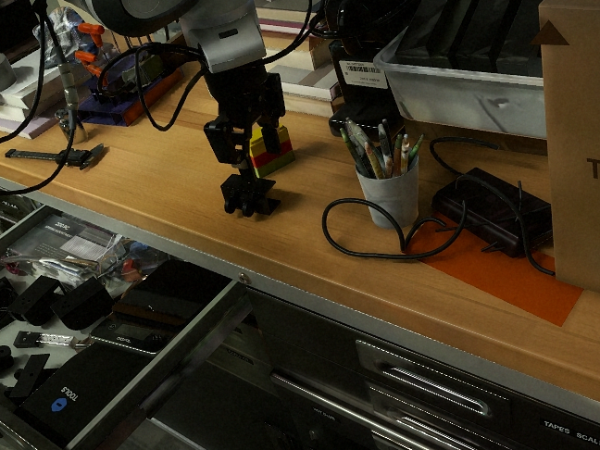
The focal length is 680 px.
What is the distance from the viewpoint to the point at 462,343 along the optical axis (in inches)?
28.63

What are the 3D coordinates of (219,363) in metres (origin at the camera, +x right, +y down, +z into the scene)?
(-0.140, 0.242, 1.194)

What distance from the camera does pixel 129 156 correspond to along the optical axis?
1.159 m

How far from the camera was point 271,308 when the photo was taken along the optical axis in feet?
3.087

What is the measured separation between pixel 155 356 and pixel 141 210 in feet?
0.745

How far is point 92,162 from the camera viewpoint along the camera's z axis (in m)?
1.160

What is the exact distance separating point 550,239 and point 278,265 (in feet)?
1.068

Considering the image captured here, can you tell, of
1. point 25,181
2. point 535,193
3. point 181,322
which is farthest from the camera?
point 25,181

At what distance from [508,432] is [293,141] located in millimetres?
538

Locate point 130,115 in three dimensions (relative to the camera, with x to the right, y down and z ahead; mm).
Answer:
(-310, -200, 1243)

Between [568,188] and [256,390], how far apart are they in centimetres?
69.5

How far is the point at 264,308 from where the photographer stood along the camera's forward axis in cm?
95.4

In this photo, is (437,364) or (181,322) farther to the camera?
(181,322)

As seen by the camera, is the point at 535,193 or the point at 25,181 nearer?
the point at 535,193

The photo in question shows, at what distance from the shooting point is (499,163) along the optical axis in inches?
36.16

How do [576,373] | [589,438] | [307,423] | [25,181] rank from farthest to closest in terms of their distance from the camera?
[25,181]
[307,423]
[589,438]
[576,373]

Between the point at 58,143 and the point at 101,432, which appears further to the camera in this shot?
the point at 58,143

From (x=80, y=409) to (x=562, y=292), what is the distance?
61.8cm

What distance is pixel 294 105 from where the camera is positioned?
44.91 inches

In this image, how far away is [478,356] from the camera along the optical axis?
2.391ft

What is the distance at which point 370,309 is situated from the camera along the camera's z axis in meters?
0.794

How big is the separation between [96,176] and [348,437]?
58.2 centimetres

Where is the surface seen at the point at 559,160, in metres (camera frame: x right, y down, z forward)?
(0.240, -0.059, 0.635)
